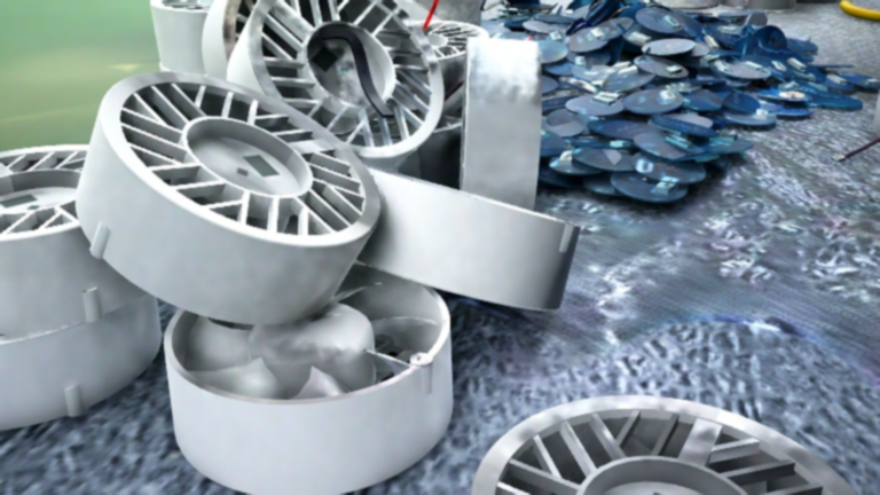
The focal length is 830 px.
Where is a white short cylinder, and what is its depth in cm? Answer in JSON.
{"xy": [148, 183], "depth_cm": 18.4}
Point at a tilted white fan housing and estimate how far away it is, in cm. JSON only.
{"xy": [499, 81], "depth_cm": 29.4}
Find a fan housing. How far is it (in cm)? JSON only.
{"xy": [496, 242], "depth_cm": 22.8}
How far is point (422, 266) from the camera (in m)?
0.228
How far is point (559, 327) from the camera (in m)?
0.267
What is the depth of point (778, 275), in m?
0.301
